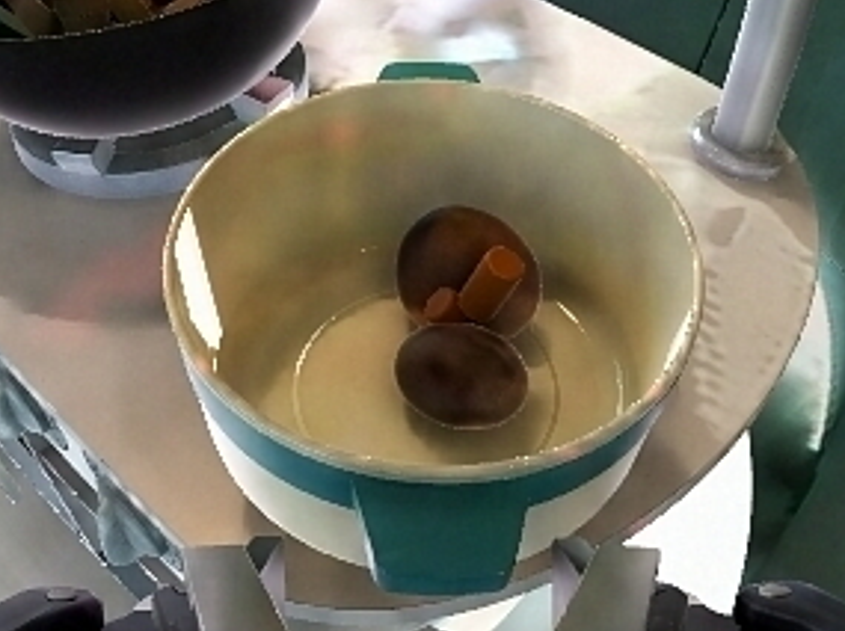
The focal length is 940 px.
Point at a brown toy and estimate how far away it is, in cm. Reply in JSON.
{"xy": [466, 282], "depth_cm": 24.9}
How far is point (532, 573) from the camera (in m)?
0.256
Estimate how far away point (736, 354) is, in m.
0.303
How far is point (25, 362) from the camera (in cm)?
29.8
